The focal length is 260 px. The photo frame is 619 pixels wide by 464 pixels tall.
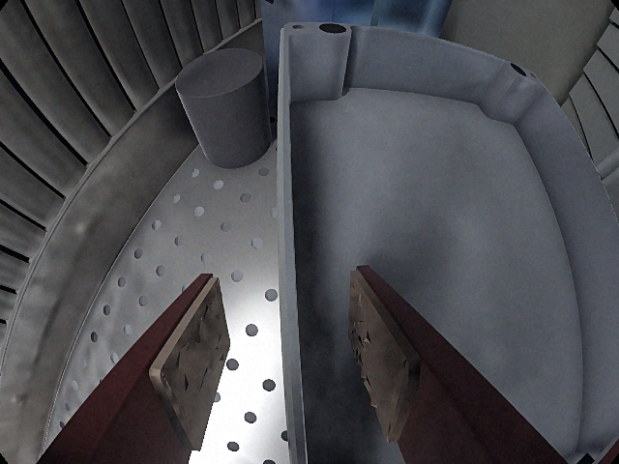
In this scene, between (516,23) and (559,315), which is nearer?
(559,315)

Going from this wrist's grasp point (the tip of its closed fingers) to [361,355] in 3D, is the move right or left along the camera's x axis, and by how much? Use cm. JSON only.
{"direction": "right", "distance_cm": 1.9}

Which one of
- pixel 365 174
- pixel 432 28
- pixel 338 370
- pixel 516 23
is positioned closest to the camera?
pixel 338 370

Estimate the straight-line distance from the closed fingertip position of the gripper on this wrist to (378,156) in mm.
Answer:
80

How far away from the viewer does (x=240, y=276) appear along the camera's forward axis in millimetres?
226

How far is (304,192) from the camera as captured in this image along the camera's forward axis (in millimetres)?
104

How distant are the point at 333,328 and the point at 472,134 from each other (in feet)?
0.43

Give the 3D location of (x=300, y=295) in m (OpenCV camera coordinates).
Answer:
(-0.003, 0.022, 0.089)

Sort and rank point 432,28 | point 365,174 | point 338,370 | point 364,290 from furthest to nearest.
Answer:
point 432,28 → point 365,174 → point 338,370 → point 364,290

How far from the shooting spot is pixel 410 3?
0.13 m

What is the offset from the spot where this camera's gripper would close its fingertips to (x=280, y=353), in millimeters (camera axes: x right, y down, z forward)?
(-18, 79, 130)

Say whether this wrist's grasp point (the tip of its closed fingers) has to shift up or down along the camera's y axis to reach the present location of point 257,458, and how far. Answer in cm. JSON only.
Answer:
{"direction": "down", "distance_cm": 17.2}

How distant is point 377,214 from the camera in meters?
0.10

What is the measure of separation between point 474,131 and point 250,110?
0.571 ft

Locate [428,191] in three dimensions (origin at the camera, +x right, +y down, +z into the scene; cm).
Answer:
(5.3, -1.8, 10.7)

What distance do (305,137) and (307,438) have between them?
123 millimetres

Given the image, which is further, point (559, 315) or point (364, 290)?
point (559, 315)

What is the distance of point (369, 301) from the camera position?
0.168 feet

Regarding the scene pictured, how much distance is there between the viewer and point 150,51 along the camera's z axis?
155mm

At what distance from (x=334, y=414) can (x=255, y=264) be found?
0.17m

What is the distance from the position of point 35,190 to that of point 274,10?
24.1 centimetres

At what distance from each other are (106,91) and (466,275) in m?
0.26

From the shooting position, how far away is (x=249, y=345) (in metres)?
0.20

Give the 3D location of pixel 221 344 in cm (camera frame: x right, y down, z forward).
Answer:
(-2.3, 2.9, 6.1)

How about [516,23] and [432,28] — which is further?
[516,23]

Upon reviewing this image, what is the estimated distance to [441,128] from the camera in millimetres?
124

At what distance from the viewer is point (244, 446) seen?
0.17 m
